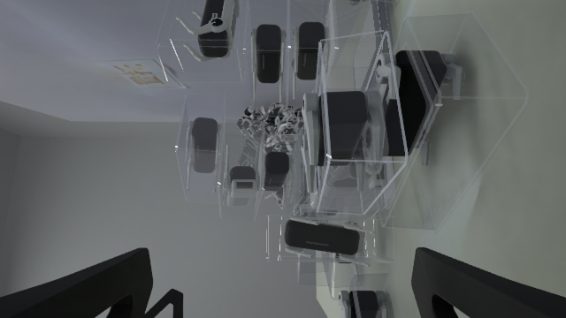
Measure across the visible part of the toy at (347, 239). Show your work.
Real span ≈ 15.9 cm
Edge pixels: (266, 238), (394, 241)
Apparent span = √((394 − 266)² + (241 − 238)²) = 128 px
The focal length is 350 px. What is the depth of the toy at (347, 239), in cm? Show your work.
Distance from the camera = focal length × real span ÷ apparent span = 350 × 15.9 ÷ 128 = 43.5 cm
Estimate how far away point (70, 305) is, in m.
0.070
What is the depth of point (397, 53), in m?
0.283
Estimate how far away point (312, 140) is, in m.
0.263
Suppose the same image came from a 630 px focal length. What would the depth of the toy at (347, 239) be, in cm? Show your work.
Distance from the camera = focal length × real span ÷ apparent span = 630 × 15.9 ÷ 128 = 78.3 cm
